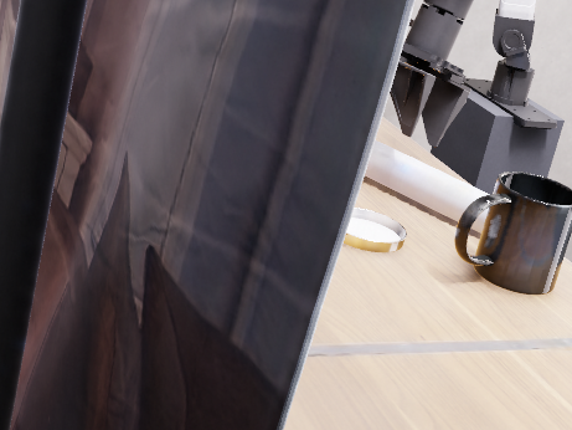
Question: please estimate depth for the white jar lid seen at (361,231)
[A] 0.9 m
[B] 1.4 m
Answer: [B] 1.4 m

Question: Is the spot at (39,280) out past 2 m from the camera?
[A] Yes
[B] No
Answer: [B] No

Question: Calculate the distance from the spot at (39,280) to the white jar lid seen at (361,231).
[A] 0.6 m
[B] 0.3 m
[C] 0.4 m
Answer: [A] 0.6 m

